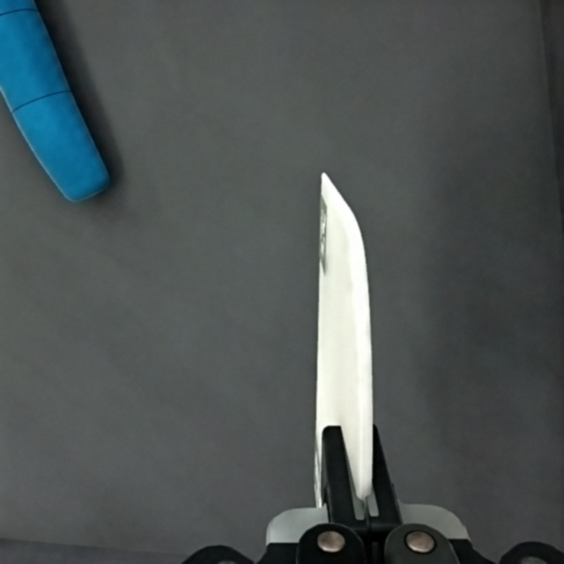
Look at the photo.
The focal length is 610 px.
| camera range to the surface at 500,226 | 22.3 centimeters |
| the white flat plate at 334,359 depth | 16.0 centimeters |
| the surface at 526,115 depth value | 20.7 centimeters |
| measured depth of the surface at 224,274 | 27.0 centimeters |
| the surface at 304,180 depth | 24.2 centimeters |
